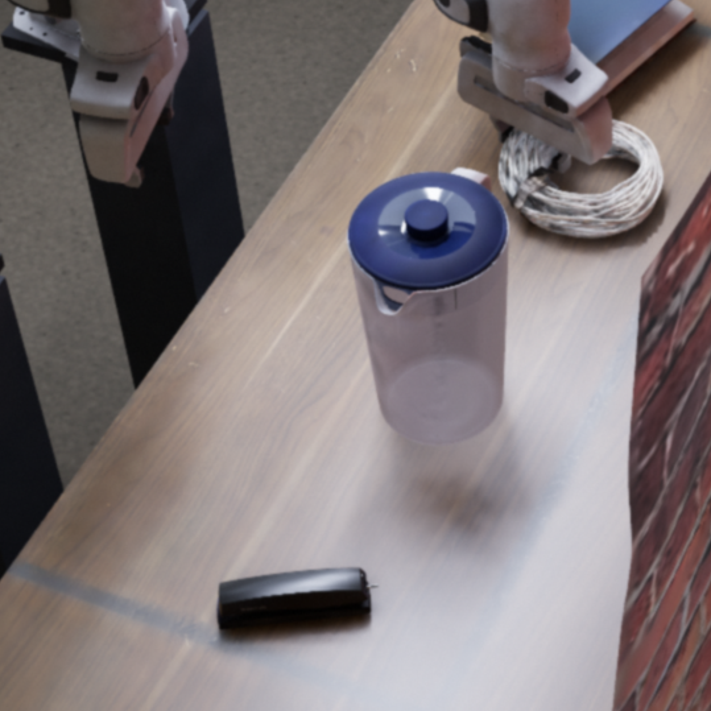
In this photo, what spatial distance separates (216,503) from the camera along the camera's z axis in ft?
8.233

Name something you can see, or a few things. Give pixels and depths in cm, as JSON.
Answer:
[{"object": "black stapler", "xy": [282, 606], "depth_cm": 238.1}, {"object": "coiled cable", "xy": [647, 187], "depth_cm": 271.6}, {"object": "blue pitcher lid", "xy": [406, 234], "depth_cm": 237.4}]

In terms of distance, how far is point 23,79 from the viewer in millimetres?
4303

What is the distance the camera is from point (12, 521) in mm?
2948

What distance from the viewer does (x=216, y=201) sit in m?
3.231

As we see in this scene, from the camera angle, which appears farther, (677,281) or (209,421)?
(209,421)

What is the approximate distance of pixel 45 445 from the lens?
2.971 meters

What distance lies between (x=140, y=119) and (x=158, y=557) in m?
0.458

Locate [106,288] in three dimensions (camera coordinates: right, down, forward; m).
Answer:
(-0.411, -0.111, 3.941)

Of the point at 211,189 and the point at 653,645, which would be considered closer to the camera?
the point at 653,645

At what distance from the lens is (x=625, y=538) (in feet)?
7.994

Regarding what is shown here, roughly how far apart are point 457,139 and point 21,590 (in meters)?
0.788

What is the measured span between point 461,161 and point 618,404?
41.7cm

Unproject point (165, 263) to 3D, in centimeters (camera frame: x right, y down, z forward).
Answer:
(-25.7, -12.5, 323.3)

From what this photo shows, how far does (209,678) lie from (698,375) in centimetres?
84.2

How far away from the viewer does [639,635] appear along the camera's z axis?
178.7cm

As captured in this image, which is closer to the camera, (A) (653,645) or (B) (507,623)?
(A) (653,645)

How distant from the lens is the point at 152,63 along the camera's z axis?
90.10 inches
